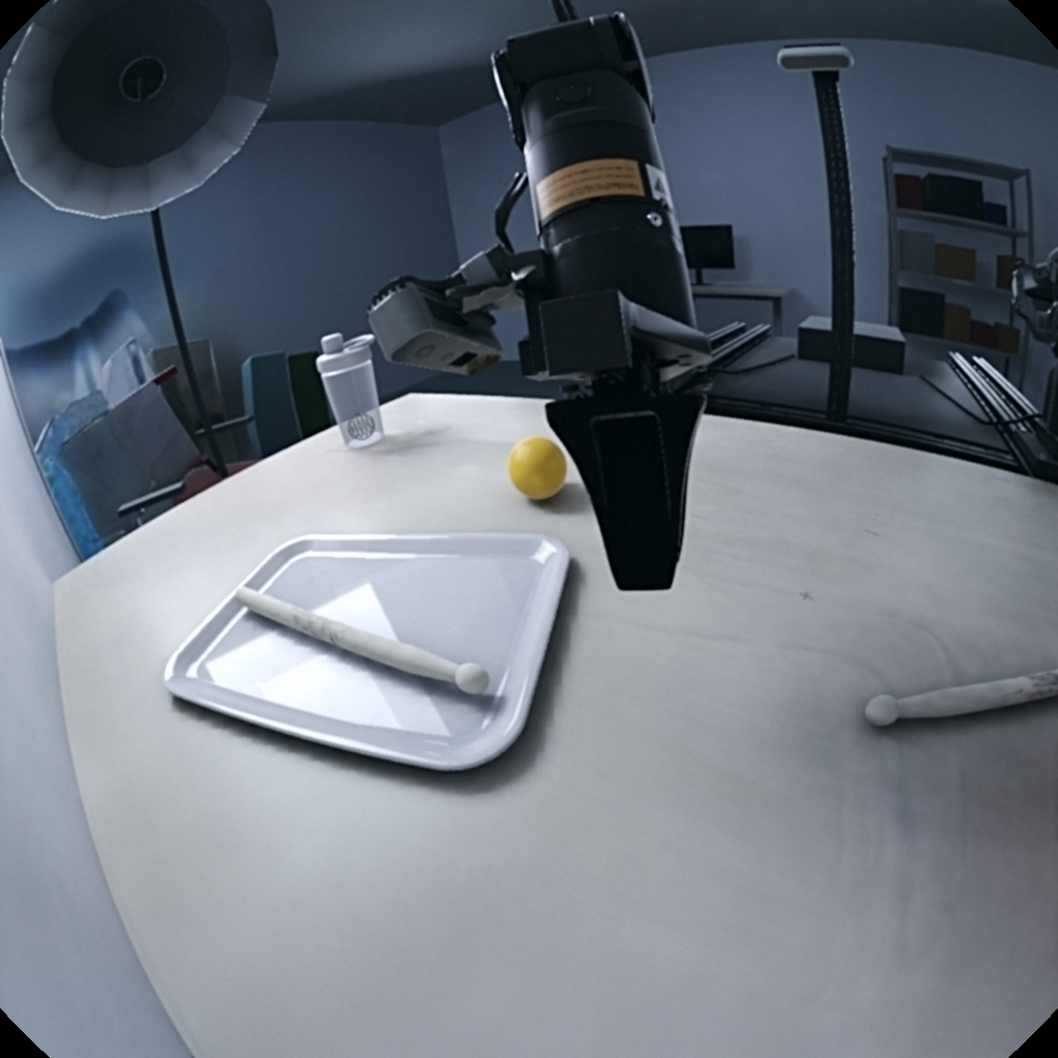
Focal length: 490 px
Operator: How much is the width of the yellow citrus fruit @ [535, 475]?
Robot: 5.1 centimetres.
Operator: What's farther from the viewpoint: the yellow citrus fruit @ [535, 475] or the clear shaker bottle @ [359, 399]?
Robot: The clear shaker bottle.
